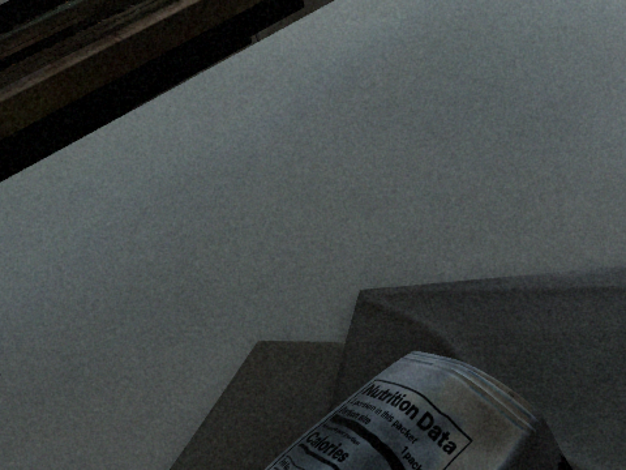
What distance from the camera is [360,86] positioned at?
0.459 meters

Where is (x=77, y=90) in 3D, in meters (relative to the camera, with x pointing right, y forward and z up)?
(-0.209, 0.672, 0.128)

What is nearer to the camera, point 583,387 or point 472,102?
point 583,387

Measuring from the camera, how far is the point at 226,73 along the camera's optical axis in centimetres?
54.2

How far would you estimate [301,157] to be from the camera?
1.344 ft

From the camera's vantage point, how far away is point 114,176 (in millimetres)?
459

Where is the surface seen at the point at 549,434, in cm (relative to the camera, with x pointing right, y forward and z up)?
(4.9, 15.5, -4.1)

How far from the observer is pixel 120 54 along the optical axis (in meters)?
0.683

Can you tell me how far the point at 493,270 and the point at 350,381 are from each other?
0.075 meters

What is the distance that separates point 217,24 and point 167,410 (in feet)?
1.709

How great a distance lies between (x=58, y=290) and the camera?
0.374 meters

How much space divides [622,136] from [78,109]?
1.671 ft

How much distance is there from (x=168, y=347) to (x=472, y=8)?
1.063ft

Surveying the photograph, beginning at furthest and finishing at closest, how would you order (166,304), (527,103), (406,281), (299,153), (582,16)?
1. (582,16)
2. (299,153)
3. (527,103)
4. (166,304)
5. (406,281)

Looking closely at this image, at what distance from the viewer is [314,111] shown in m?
0.450

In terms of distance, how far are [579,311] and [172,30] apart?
54.4 centimetres

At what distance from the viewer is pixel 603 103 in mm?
364

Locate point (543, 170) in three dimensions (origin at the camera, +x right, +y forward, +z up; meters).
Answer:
(0.103, 0.335, 0.029)

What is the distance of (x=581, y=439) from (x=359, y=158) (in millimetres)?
207

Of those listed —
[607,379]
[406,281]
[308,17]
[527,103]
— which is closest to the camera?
[607,379]

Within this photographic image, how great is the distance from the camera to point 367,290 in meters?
0.300

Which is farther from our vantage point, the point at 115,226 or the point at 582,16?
the point at 582,16

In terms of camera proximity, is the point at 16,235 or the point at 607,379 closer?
the point at 607,379
